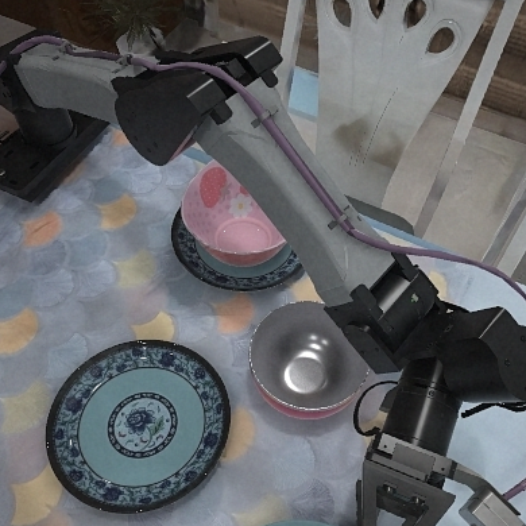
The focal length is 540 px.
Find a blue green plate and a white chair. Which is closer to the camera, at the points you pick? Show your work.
Blue green plate: at (163, 444), depth: about 54.2 cm
White chair: at (374, 57), depth: about 95.8 cm
Depths: 54.2 < 95.8
Answer: blue green plate
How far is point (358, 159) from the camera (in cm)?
108.5
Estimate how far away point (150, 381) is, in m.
0.576
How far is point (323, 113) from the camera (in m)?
1.054
